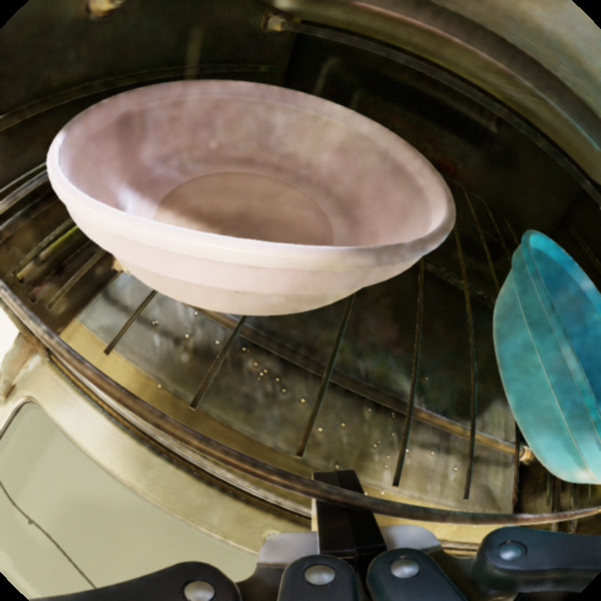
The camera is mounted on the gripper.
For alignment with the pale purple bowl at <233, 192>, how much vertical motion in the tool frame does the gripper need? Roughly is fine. up 11cm
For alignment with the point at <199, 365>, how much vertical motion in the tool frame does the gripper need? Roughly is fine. up 3cm
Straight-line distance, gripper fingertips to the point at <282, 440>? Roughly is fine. 6cm
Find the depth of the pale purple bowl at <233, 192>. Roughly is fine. 10cm
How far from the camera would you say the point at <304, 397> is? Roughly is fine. 14cm
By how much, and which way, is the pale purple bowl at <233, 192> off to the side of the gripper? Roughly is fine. left 4cm
